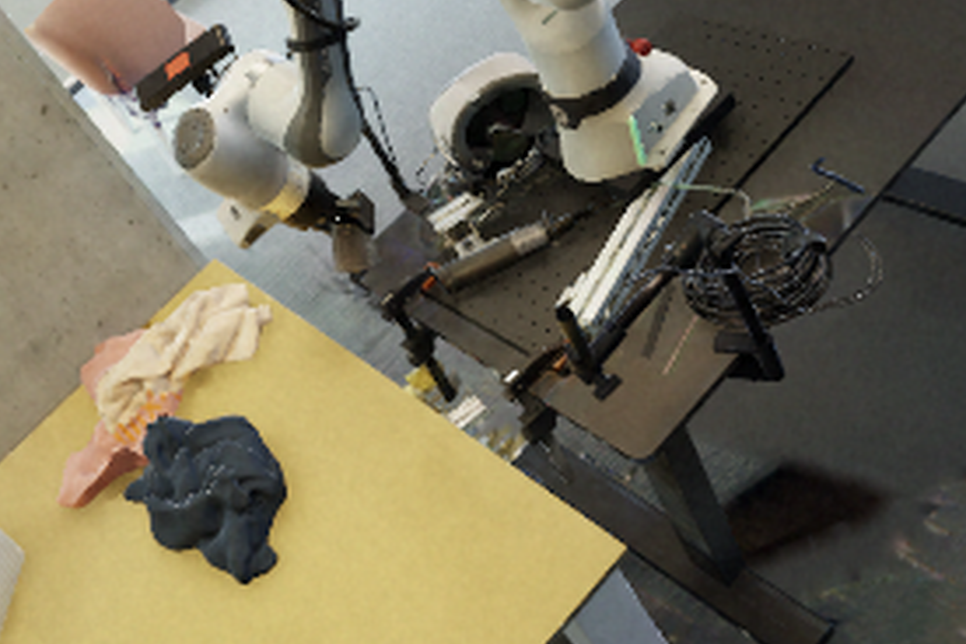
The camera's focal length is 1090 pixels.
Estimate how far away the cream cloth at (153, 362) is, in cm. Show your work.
Actual size: about 26.1 cm
Edge pixels: (98, 392), (255, 308)
Size in the image = sqrt((255 - 98)^2 + (392 - 308)^2) = 178 px
Depth = focal length * actual size / size in the image = 1090 * 26.1 / 178 = 159.8 cm
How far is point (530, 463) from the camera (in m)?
2.14
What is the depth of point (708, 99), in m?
1.44
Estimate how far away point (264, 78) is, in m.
1.23
